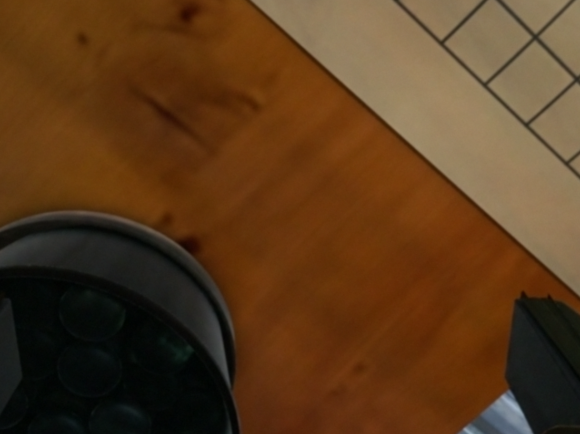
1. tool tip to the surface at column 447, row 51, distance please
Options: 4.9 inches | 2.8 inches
4.9 inches
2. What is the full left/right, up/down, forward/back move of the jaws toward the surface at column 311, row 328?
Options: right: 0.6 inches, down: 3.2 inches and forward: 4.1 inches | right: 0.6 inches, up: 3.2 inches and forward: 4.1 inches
right: 0.6 inches, down: 3.2 inches and forward: 4.1 inches
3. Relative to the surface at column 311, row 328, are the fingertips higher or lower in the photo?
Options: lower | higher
higher
